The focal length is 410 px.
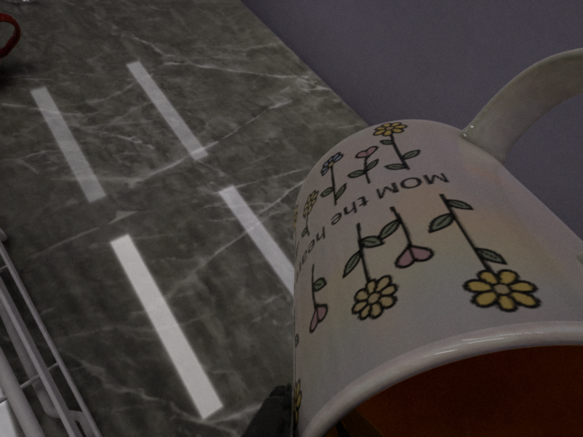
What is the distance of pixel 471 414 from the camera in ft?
0.461

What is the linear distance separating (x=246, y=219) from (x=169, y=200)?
75 mm

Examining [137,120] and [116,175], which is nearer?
[116,175]

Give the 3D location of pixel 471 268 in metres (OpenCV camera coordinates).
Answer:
(0.034, 0.010, 0.079)

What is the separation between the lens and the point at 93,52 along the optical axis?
19.63 inches

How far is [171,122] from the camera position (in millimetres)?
450

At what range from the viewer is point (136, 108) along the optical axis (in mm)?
455

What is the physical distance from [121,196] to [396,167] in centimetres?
32.8

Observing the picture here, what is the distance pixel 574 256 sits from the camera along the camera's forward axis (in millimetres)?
84

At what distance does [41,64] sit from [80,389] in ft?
1.235

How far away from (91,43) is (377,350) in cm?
55.9

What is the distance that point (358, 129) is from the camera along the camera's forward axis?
47.9cm

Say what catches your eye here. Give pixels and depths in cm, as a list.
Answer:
- red-orange cup [8, 48]: 44.7 cm
- white wire dish rack [7, 376]: 16.6 cm

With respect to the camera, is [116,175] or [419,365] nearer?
[419,365]

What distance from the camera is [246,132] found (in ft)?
1.492

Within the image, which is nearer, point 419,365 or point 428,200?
point 419,365

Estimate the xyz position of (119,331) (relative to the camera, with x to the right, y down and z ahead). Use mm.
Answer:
(-134, 88, 321)

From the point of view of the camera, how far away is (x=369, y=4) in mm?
411
